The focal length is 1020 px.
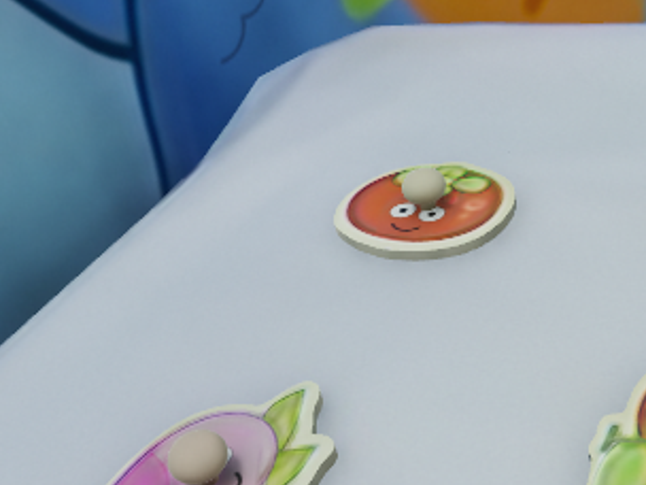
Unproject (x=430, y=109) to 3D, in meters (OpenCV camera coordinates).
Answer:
(0.037, -0.046, 0.353)

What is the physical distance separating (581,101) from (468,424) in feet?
0.494

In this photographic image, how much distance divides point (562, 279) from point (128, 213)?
16.7 cm

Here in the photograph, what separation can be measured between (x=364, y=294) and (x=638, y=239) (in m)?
0.074

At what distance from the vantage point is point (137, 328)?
283 mm

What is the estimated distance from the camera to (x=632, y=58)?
0.341 meters

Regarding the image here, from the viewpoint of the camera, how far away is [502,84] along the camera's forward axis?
35.4 cm

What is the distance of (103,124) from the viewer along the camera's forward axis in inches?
13.97

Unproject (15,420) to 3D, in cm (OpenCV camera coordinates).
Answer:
(-7.5, 4.4, 26.1)

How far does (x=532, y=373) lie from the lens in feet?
0.750

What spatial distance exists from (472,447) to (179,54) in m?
0.244

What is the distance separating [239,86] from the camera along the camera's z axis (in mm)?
444

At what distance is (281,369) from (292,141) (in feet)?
0.405

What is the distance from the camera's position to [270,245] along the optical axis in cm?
30.3

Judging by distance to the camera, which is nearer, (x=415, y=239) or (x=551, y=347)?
(x=551, y=347)

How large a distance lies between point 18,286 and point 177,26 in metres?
0.136

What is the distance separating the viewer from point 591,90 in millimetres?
335

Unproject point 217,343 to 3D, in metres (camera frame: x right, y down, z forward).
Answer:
(-0.027, 0.026, 0.268)

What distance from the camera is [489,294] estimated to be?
257 mm
